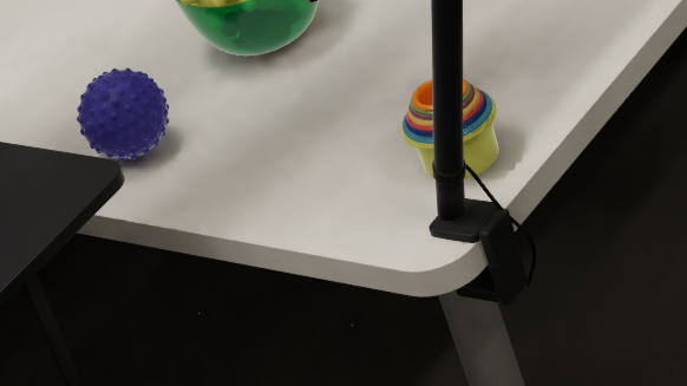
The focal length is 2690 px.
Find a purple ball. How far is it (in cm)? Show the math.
Pixel: (131, 113)
Endpoints: (81, 101), (165, 126)
Apparent span = √((165 − 81)² + (126 − 101)²) = 88 px
Actual span ≈ 8.1 cm
Distance = focal length × actual span / apparent span = 2690 × 8.1 / 88 = 247.6 cm
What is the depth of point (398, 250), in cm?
228.1
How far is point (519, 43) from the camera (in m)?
2.51
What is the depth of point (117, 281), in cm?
349.0
